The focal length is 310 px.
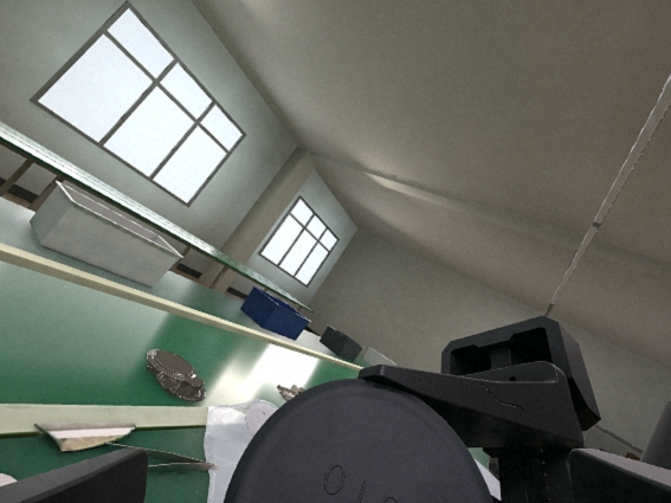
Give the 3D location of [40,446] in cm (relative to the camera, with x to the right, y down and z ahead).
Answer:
(-25.9, 17.3, 29.0)

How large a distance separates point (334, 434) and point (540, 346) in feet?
0.392

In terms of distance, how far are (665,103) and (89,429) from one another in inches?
54.95

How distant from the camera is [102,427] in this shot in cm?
34.0

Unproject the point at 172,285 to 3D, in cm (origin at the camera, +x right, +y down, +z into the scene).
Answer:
(-55.5, 11.7, 109.6)

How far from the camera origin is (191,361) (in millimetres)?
670

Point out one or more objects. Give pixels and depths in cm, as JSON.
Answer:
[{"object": "elongated strip", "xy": [99, 434], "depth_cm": 33.1}, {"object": "grey-brown metallic component", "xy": [162, 366], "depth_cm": 51.7}, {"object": "metal tweezers", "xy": [191, 463], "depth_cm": 37.3}, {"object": "parts bin", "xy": [70, 215], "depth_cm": 71.7}]

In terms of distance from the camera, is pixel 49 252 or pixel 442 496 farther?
pixel 49 252

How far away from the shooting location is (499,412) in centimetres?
9.7

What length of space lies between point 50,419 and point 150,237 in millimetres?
807

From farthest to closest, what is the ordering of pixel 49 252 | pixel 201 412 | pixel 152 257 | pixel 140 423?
pixel 152 257, pixel 49 252, pixel 201 412, pixel 140 423

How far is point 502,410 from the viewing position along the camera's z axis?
0.098 m

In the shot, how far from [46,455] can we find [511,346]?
38.6 cm

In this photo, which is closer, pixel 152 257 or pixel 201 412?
pixel 201 412

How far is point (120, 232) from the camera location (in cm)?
79.8

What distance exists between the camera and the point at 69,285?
65.3 centimetres

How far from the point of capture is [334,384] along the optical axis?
0.094 metres

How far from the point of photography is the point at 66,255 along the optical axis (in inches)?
29.27
